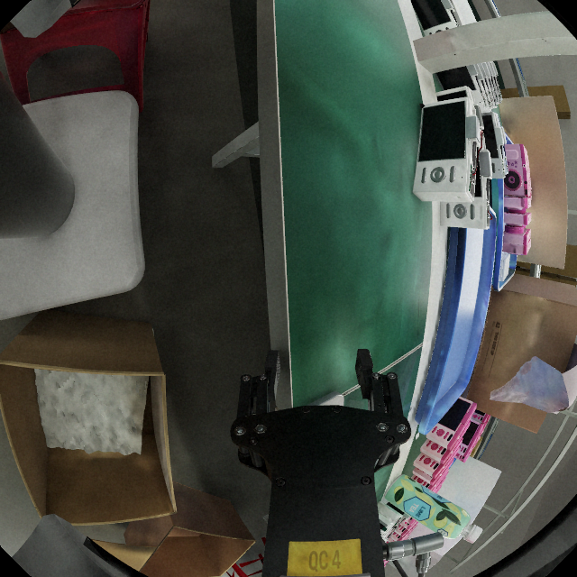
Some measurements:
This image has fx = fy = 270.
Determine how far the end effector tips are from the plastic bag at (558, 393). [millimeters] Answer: 438 millimeters
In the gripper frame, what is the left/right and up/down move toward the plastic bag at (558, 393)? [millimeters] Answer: 415 millimeters to the right, 136 millimeters down
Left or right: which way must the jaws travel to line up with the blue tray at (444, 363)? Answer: right
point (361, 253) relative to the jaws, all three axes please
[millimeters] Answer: 34 millimeters to the right, 61 millimeters up, 57 millimeters forward
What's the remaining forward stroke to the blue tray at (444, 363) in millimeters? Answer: 98 millimeters
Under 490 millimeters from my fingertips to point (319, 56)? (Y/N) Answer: Y
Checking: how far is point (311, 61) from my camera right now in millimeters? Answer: 143 millimeters
